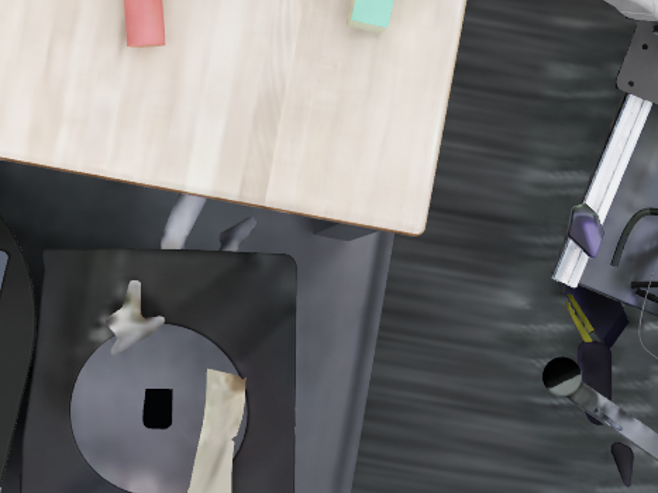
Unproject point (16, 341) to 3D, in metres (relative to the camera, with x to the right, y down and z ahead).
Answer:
(-0.344, 0.105, 3.924)

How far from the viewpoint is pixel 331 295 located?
176.12 inches

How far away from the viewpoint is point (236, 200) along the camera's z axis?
3480 mm

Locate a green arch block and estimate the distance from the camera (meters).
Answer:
(375, 3), 3.413 meters

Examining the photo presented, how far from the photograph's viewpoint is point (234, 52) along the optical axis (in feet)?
11.425

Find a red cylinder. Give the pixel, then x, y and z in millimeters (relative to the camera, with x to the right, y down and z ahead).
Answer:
(145, 14), at (-177, -224, 3440)

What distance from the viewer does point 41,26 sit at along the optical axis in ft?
11.393

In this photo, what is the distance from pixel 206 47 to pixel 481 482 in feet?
3.780

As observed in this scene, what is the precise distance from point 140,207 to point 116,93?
99.4 cm

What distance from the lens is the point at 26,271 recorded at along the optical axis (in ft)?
12.878

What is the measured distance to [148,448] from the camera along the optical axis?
414.0 centimetres

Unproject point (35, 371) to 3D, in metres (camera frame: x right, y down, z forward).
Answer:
(-0.323, 0.137, 3.928)

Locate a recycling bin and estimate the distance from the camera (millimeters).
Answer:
(174, 352), 4145 millimeters

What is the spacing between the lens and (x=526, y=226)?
14.723ft

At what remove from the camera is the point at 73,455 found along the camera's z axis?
154.62 inches
